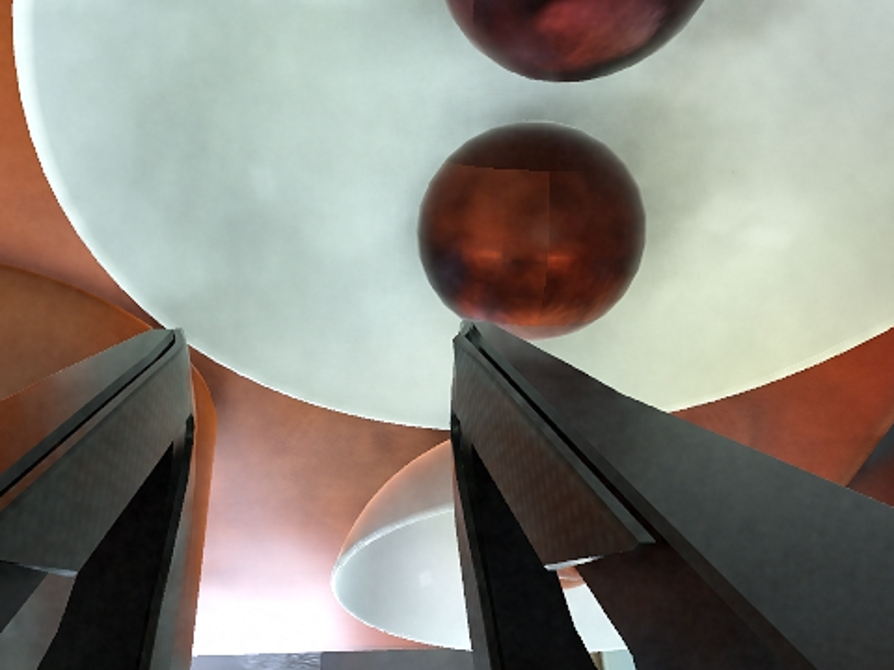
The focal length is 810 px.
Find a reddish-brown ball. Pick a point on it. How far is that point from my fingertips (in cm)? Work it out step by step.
Where the fingertips would meet: at (328, 383), depth ≈ 10.2 cm
Reddish-brown ball: at (529, 205), depth ≈ 14.9 cm
Forward = object depth - fingertip depth = 14.9 - 10.2 = 4.7 cm
Right of the fingertips ≈ 3.6 cm
Down from the fingertips ≈ -3.0 cm
Total distance = sqrt(forward^2 + right^2 + down^2) = sqrt(4.7^2 + 3.6^2 + (-3.0)^2) = 6.6 cm
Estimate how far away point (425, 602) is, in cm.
35.5
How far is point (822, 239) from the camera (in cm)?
17.2
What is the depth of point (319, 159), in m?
0.184
